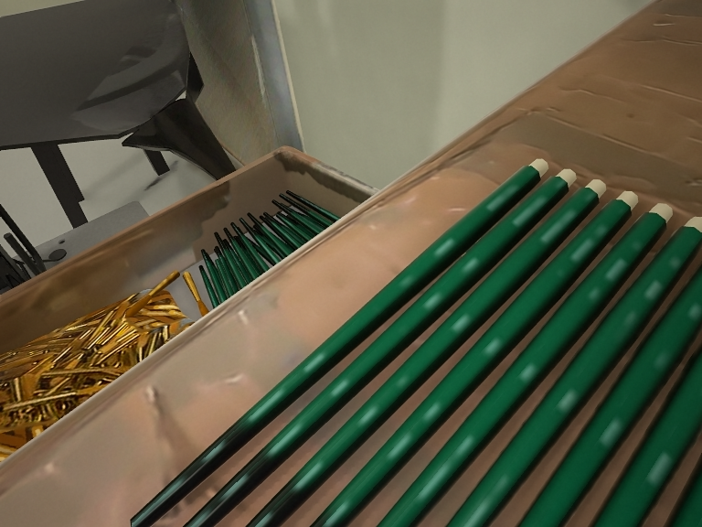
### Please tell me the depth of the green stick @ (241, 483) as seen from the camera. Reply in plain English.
The z-distance from the camera to the green stick @ (241, 483) is 3.6 in.

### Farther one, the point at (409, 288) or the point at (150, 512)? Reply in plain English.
Of the point at (409, 288) and the point at (150, 512), the one sitting further away is the point at (409, 288).

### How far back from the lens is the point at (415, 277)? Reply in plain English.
The point at (415, 277) is at a depth of 4.7 in.

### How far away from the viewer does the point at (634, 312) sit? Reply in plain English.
The distance between the lens and the point at (634, 312) is 4.1 in.

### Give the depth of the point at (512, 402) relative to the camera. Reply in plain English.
Measured from the camera, the point at (512, 402) is 3.8 in away.

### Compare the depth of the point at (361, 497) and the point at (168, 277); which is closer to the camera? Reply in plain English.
Between the point at (361, 497) and the point at (168, 277), the one more in the foreground is the point at (361, 497).

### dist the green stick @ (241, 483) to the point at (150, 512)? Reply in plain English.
From the green stick @ (241, 483) to the point at (150, 512) it is 0.7 in.

